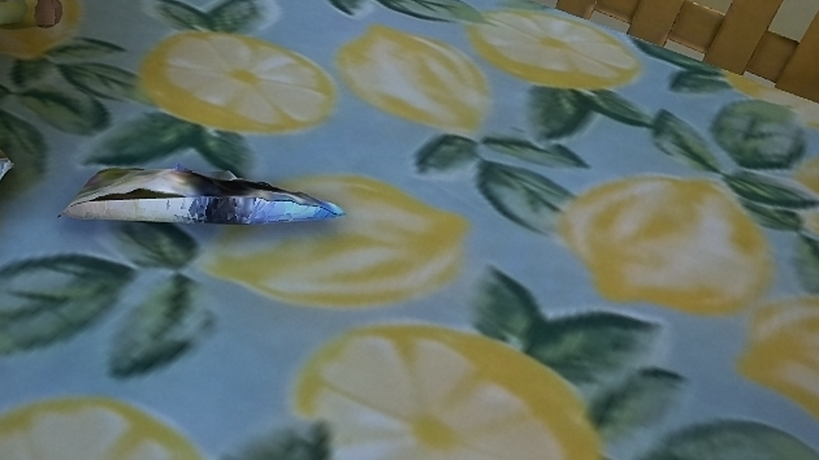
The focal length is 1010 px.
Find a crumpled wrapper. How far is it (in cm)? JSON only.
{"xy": [113, 183], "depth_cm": 31.2}
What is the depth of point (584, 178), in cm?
37.1
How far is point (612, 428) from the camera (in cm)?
27.2
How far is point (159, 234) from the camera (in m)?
0.310
